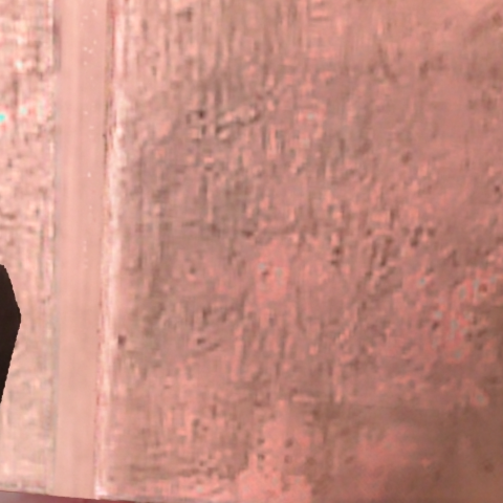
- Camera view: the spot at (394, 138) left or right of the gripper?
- Relative to the end effector, the spot at (394, 138) falls on the right.
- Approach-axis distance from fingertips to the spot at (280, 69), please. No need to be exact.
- Looking down the gripper's axis, the fingertips are behind the spot at (280, 69) by 0.05 m.
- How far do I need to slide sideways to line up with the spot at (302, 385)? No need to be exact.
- Compared with the fingertips, the spot at (302, 385) sits off to the side by 0.01 m to the right.
